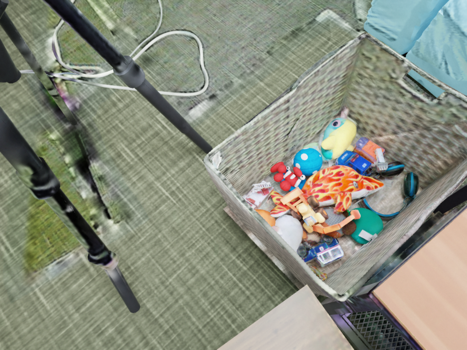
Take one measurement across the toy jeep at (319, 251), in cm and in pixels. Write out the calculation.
Actual size ≈ 7.2 cm
Edge pixels: (314, 239), (325, 265)
Apparent size = √((325 - 314)² + (265 - 239)²) = 28 px
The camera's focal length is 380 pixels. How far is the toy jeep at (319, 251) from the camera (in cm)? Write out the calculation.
Distance = focal length × actual size / apparent size = 380 × 7.2 / 28 = 97.7 cm
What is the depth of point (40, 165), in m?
0.69
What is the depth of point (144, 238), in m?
1.08
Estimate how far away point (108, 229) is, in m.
1.10
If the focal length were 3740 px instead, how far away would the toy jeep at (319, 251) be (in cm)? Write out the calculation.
Distance = focal length × actual size / apparent size = 3740 × 7.2 / 28 = 961.7 cm
